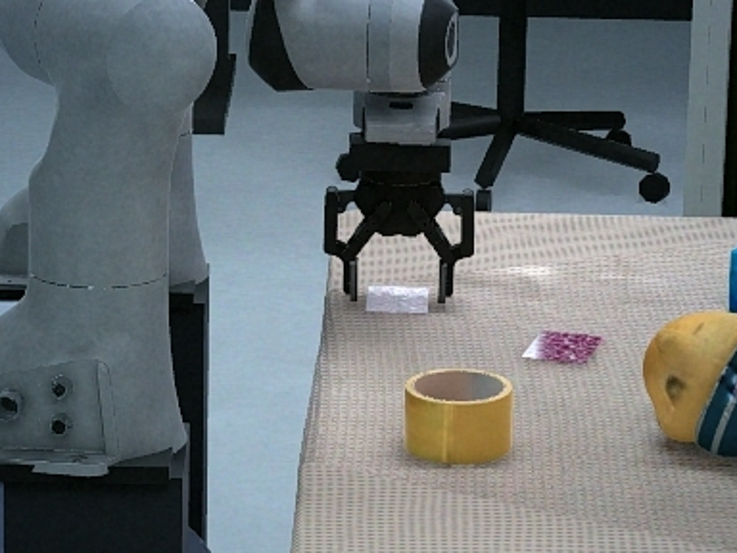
Prompt: Tell me the distance between the spot at pixel (601,248) and the pink patterned square at (586,346). A rough figure will do.
Response: 1ft

Prompt: Checking: how far is the spot at pixel (724,271) from the yellow tape roll at (463,404)? A rough figure will do.
Response: 2ft

Prompt: What's the camera's distance to the yellow tape roll at (463,404)? A rough figure will do.
Response: 9ft

Prompt: Does the pink patterned square at (586,346) sit beyond the 6ft mark from the camera? Answer yes or no.
Response: yes

